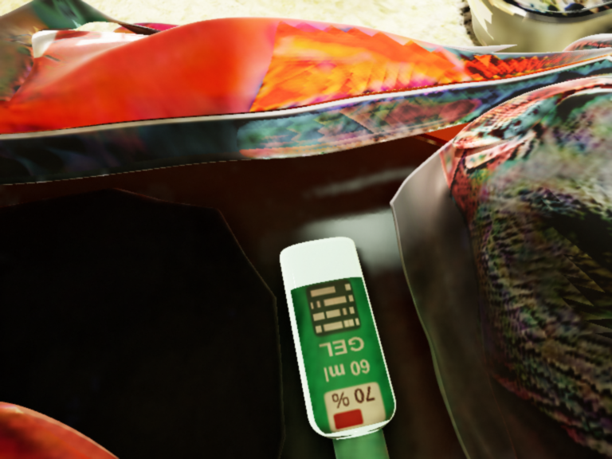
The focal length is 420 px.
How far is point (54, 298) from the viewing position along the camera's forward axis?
0.559ft

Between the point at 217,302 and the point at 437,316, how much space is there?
0.300 feet

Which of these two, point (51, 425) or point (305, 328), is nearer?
point (51, 425)

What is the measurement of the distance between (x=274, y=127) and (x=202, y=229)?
0.06m

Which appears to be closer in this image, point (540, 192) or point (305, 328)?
point (540, 192)

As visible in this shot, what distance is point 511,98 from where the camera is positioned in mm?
163

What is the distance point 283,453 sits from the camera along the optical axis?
0.19m

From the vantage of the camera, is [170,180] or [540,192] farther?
[170,180]

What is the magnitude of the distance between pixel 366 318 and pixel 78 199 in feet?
0.47

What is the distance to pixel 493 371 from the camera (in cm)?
12.7

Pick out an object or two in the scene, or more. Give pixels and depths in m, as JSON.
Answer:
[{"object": "bottle", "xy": [347, 358], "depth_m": 0.184}]

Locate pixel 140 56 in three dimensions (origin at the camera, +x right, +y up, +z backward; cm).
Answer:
(-6.3, 6.7, -16.1)

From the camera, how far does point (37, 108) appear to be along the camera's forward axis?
0.14m

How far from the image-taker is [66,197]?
19.7 centimetres

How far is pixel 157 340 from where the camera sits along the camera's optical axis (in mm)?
168

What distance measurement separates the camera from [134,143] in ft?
0.48

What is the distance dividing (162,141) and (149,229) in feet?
0.18

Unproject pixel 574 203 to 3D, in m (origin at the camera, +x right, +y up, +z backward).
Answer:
(0.078, 0.008, -0.122)
